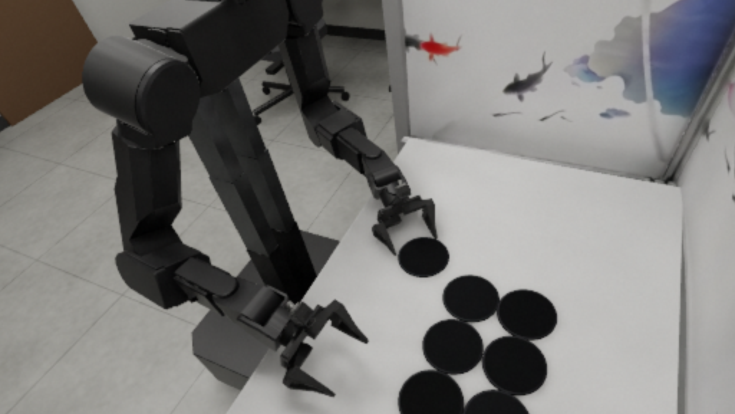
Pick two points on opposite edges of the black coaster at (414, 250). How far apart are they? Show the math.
Real size ≈ 11.2 cm
Edge pixels: (397, 257), (448, 257)
Size in pixels = 448 − 397 = 51 px
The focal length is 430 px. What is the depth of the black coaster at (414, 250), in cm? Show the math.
Distance from the camera = focal length × real size / size in pixels = 430 × 11.2 / 51 = 94.4 cm
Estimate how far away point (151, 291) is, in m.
0.790
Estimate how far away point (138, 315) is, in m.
1.843
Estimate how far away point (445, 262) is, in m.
0.929
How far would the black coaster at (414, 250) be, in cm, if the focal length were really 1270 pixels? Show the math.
Distance from the camera = focal length × real size / size in pixels = 1270 × 11.2 / 51 = 278.9 cm
